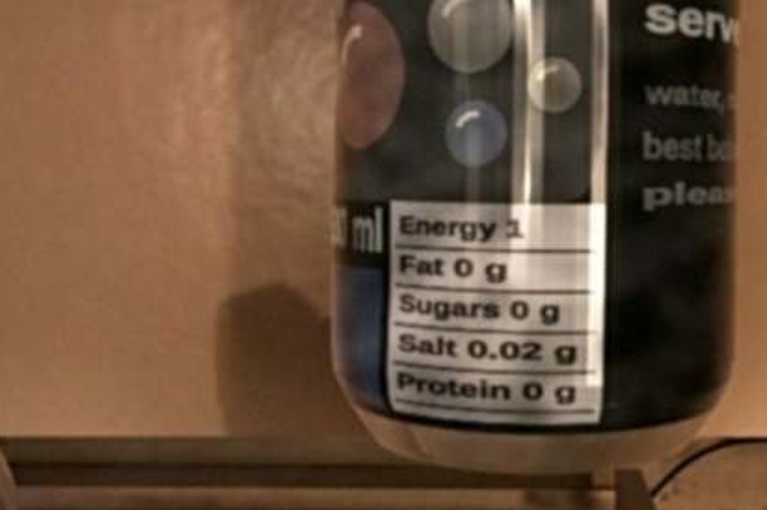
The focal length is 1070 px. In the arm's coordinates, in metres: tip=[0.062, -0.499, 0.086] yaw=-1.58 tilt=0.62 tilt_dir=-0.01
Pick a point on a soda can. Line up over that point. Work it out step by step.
Soda can: at (611, 99)
Spot straight below the gripper: (522, 333)
Offset right in the picture ≈ 0.013 m
Offset up in the picture ≈ 0.031 m
Picture right, in the arm's axes = (cos(yaw), sin(yaw)) = (cos(-1.58), sin(-1.58)) = (-0.009, -1.000)
Picture up, in the arm's axes = (-sin(yaw), cos(yaw)) = (1.000, -0.009)
Move = offset right × picture right + offset up × picture up = 0.013 × (-0.009, -1.000) + 0.031 × (1.000, -0.009) = (0.031, -0.013) m
New position = tip + move = (0.062, -0.499) + (0.031, -0.013) = (0.093, -0.512) m
Distance to move = √(0.031² + (-0.013)²) = 0.034 m
Already lined up (within 0.02 m)? 0.034 ≥ 0.02, so no
